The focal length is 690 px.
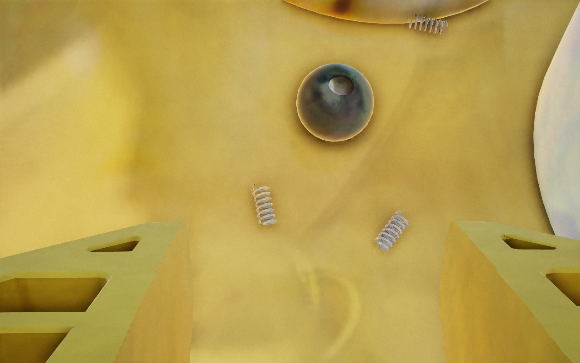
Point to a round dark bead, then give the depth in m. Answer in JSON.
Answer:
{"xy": [345, 105], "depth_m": 0.153}

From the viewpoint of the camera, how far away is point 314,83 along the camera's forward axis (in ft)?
0.508

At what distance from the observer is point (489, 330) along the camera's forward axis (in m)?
0.068

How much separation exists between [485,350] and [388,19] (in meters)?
0.127

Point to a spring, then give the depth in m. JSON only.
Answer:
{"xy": [431, 25], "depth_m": 0.180}

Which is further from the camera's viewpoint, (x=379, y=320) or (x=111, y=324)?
(x=379, y=320)

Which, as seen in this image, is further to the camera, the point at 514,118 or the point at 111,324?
the point at 514,118

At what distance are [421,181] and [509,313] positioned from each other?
0.351 ft

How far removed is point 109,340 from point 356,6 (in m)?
0.143

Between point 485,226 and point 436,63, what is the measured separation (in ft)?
0.349

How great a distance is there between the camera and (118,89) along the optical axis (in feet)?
0.548

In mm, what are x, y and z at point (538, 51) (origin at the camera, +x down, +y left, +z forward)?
(-35, -67, 186)

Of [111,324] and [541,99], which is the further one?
[541,99]

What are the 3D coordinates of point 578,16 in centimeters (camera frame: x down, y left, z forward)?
(-3.6, -6.2, 14.9)

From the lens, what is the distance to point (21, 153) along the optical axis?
0.158m

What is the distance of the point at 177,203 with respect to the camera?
0.157m

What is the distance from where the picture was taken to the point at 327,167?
0.165m

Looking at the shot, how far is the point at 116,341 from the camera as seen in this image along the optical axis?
5.0cm

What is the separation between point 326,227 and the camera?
0.159 metres
